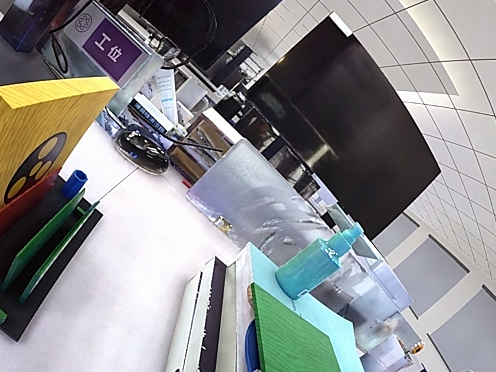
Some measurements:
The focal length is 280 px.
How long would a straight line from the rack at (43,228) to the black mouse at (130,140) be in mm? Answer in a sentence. The actual distance between the rack at (43,228) and the black mouse at (130,140) is close to 308 mm.
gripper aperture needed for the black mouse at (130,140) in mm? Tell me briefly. In reality, the black mouse at (130,140) is 55 mm wide.
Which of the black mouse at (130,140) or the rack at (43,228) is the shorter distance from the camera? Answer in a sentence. Between the black mouse at (130,140) and the rack at (43,228), the one closer to the camera is the rack.
